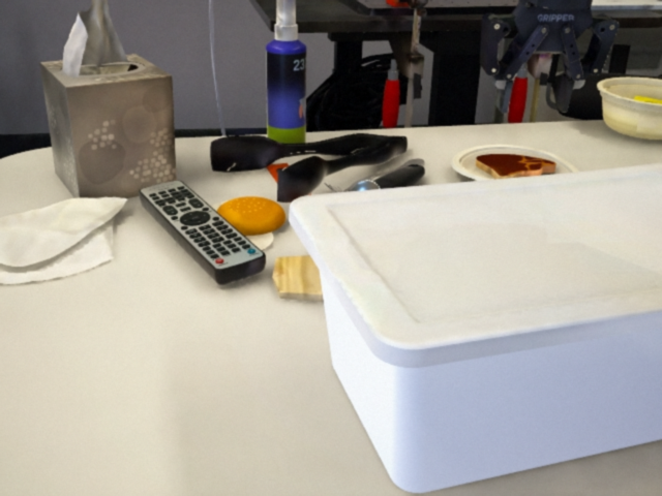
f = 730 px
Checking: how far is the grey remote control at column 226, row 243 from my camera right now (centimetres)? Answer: Roughly 66.1 centimetres.
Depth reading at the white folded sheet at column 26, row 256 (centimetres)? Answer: Roughly 66.0 centimetres.
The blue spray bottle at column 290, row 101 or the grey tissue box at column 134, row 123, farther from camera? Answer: The blue spray bottle.
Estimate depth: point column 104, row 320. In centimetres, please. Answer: Roughly 58.4 centimetres.
